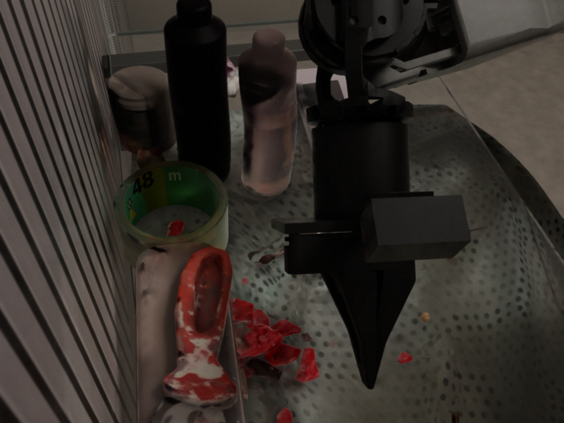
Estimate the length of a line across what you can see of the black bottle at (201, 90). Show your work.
True size: about 4.6 cm
Edge pixels: (169, 92), (227, 90)
Apparent size = sqrt((227 - 169)^2 + (92 - 90)^2) = 58 px
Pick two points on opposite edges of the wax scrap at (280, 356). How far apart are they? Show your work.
True size: about 2.1 cm
Edge pixels: (271, 363), (295, 347)
Apparent size = sqrt((295 - 271)^2 + (363 - 347)^2) = 29 px
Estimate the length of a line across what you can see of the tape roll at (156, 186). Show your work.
True size: about 8.8 cm
Edge pixels: (115, 222), (227, 198)
Apparent size = sqrt((227 - 115)^2 + (222 - 198)^2) = 115 px
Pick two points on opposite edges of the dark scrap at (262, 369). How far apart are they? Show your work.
True size: about 2.6 cm
Edge pixels: (246, 362), (280, 377)
Apparent size = sqrt((280 - 246)^2 + (377 - 362)^2) = 37 px
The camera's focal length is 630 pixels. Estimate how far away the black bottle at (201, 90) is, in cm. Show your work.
Depth = focal length * true size / apparent size = 630 * 4.6 / 58 = 50.0 cm
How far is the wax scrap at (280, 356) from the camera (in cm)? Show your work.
Depth = focal length * true size / apparent size = 630 * 2.1 / 29 = 45.6 cm
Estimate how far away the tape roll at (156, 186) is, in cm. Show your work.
Depth = focal length * true size / apparent size = 630 * 8.8 / 115 = 48.2 cm
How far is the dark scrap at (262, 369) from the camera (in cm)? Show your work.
Depth = focal length * true size / apparent size = 630 * 2.6 / 37 = 44.3 cm
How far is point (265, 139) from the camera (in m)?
0.519
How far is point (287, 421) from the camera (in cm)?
42.6
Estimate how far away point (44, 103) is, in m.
0.322
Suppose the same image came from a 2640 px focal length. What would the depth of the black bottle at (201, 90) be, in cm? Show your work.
Depth = focal length * true size / apparent size = 2640 * 4.6 / 58 = 209.4 cm
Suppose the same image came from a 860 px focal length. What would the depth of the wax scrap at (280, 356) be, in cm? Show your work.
Depth = focal length * true size / apparent size = 860 * 2.1 / 29 = 62.3 cm
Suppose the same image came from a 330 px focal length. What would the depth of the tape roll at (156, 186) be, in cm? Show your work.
Depth = focal length * true size / apparent size = 330 * 8.8 / 115 = 25.3 cm
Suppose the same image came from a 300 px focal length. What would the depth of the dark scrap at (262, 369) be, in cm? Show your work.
Depth = focal length * true size / apparent size = 300 * 2.6 / 37 = 21.1 cm
